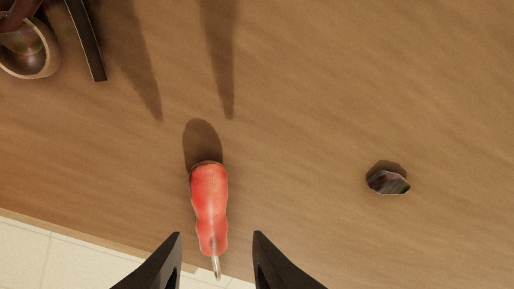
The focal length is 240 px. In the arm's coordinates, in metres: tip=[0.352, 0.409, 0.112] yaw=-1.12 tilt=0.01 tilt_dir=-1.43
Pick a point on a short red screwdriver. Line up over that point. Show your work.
Short red screwdriver: at (210, 224)
Going straight down, the gripper lands at: (216, 212)
Error right in the picture ~ -0.003 m
Error up in the picture ~ -0.009 m
Picture right, in the arm's axes = (cos(yaw), sin(yaw)) = (cos(-1.12), sin(-1.12)) = (0.436, -0.900)
Picture up, in the arm's axes = (-sin(yaw), cos(yaw)) = (0.900, 0.436)
Move = error right * picture right + error up * picture up = -0.003 * (0.436, -0.900) + (-0.009) * (0.900, 0.436) = (-0.009, -0.001) m
New position = tip + move = (0.352, 0.409) + (-0.009, -0.001) = (0.343, 0.408) m
Length of the move = sqrt((-0.009)**2 + (-0.001)**2) = 0.009 m
Lined up before moving (within 0.02 m)? 0.009 < 0.02, so yes
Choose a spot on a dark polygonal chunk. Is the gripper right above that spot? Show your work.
Dark polygonal chunk: at (377, 182)
Going straight down, the gripper lands at: (216, 212)
Error right in the picture ~ 0.097 m
Error up in the picture ~ 0.010 m
Picture right, in the arm's axes = (cos(yaw), sin(yaw)) = (cos(-1.12), sin(-1.12)) = (0.436, -0.900)
Picture up, in the arm's axes = (-sin(yaw), cos(yaw)) = (0.900, 0.436)
Move = error right * picture right + error up * picture up = 0.097 * (0.436, -0.900) + 0.010 * (0.900, 0.436) = (0.051, -0.083) m
New position = tip + move = (0.352, 0.409) + (0.051, -0.083) = (0.403, 0.326) m
Length of the move = sqrt(0.051**2 + (-0.083)**2) = 0.097 m
Lined up (within 0.02 m)? 0.097 >= 0.02, so no
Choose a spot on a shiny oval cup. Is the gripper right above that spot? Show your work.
Shiny oval cup: at (40, 45)
Going straight down, the gripper lands at: (216, 212)
Error right in the picture ~ -0.079 m
Error up in the picture ~ 0.082 m
Picture right, in the arm's axes = (cos(yaw), sin(yaw)) = (cos(-1.12), sin(-1.12)) = (0.436, -0.900)
Picture up, in the arm's axes = (-sin(yaw), cos(yaw)) = (0.900, 0.436)
Move = error right * picture right + error up * picture up = -0.079 * (0.436, -0.900) + 0.082 * (0.900, 0.436) = (0.039, 0.107) m
New position = tip + move = (0.352, 0.409) + (0.039, 0.107) = (0.391, 0.516) m
Length of the move = sqrt(0.039**2 + 0.107**2) = 0.114 m
Lined up (within 0.02 m)? 0.114 >= 0.02, so no
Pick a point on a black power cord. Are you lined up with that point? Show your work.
Black power cord: at (96, 59)
Going straight down, the gripper lands at: (216, 212)
Error right in the picture ~ -0.054 m
Error up in the picture ~ 0.076 m
Picture right, in the arm's axes = (cos(yaw), sin(yaw)) = (cos(-1.12), sin(-1.12)) = (0.436, -0.900)
Picture up, in the arm's axes = (-sin(yaw), cos(yaw)) = (0.900, 0.436)
Move = error right * picture right + error up * picture up = -0.054 * (0.436, -0.900) + 0.076 * (0.900, 0.436) = (0.045, 0.082) m
New position = tip + move = (0.352, 0.409) + (0.045, 0.082) = (0.397, 0.491) m
Length of the move = sqrt(0.045**2 + 0.082**2) = 0.094 m
Lined up (within 0.02 m)? 0.094 >= 0.02, so no
